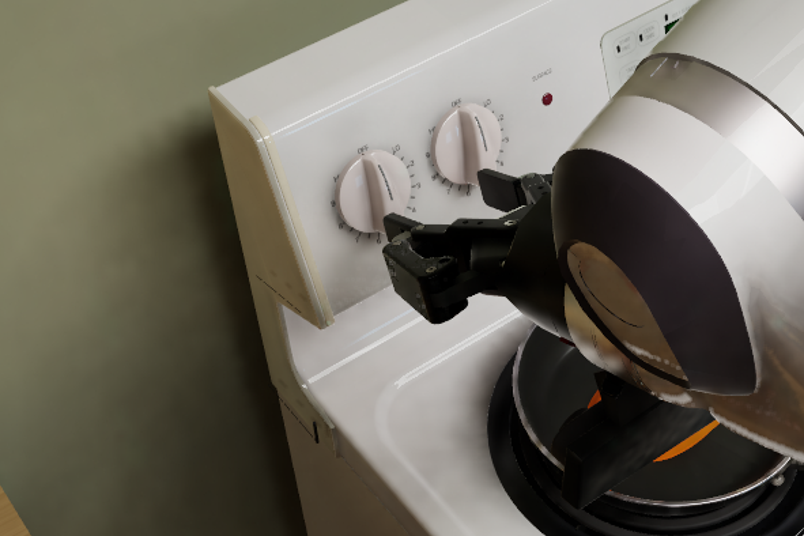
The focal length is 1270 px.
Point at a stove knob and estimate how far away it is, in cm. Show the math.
Pixel: (363, 177)
Edges: (359, 231), (386, 151)
Apparent size = √((386 − 359)² + (231 − 151)²) = 84 px
True size ≈ 5.2 cm
Distance = focal length × true size / apparent size = 1270 × 5.2 / 84 = 78.6 cm
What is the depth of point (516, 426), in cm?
91.6
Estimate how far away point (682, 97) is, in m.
0.418
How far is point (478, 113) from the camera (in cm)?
80.7
